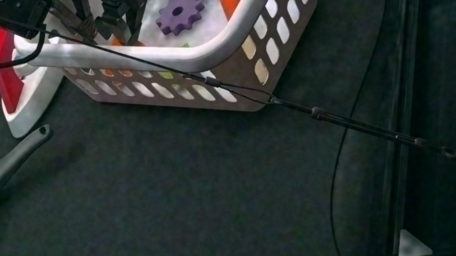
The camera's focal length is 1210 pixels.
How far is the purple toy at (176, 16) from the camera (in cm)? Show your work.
Actual span ≈ 5.2 cm
Edges: (159, 29), (200, 0)
Span in pixels = √((200 − 159)² + (29 − 0)²) = 50 px
Depth = focal length × actual span / span in pixels = 1210 × 5.2 / 50 = 125.8 cm
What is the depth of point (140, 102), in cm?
120.3
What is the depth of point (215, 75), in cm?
108.0
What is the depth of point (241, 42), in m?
1.039
